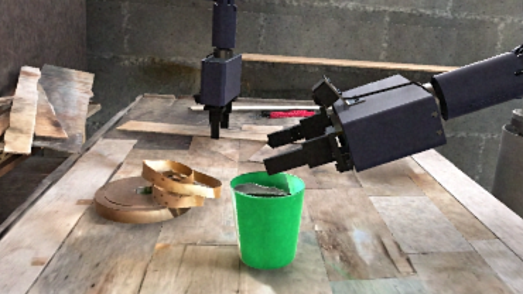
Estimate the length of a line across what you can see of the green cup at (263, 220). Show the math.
Real span ≈ 7.1 cm
Endpoints: (234, 220), (301, 220)
Span in the image = 301 − 234 = 67 px
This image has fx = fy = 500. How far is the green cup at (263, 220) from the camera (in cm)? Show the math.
Depth = focal length × real span / span in the image = 500 × 7.1 / 67 = 53.0 cm
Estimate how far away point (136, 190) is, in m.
0.679
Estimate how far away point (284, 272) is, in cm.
54.0
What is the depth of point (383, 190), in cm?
79.1
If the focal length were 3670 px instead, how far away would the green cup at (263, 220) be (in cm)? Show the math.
Depth = focal length × real span / span in the image = 3670 × 7.1 / 67 = 388.9 cm
